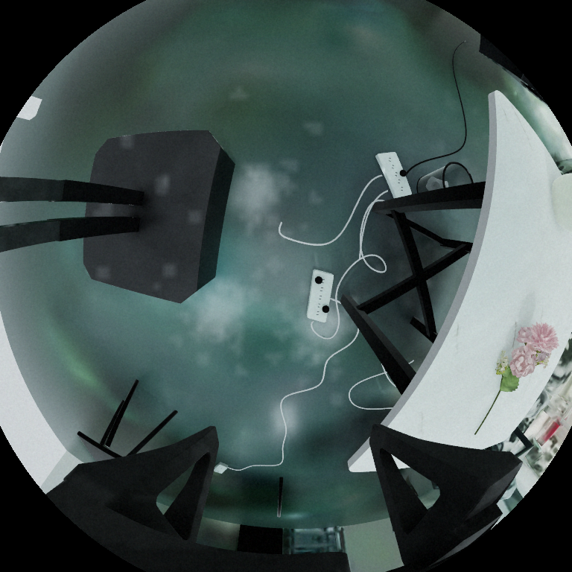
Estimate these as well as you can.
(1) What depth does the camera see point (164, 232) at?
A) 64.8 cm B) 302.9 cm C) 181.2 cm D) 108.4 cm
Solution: A) 64.8 cm
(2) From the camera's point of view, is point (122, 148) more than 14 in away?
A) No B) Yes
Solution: B) Yes
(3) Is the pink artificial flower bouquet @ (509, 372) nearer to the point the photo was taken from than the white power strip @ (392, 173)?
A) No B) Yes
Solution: B) Yes
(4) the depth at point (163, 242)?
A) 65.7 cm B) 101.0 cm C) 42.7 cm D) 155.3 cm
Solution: A) 65.7 cm
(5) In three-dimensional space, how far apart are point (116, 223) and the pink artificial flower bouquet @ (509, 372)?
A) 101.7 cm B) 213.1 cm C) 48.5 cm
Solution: A) 101.7 cm
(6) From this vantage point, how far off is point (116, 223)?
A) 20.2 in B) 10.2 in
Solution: A) 20.2 in
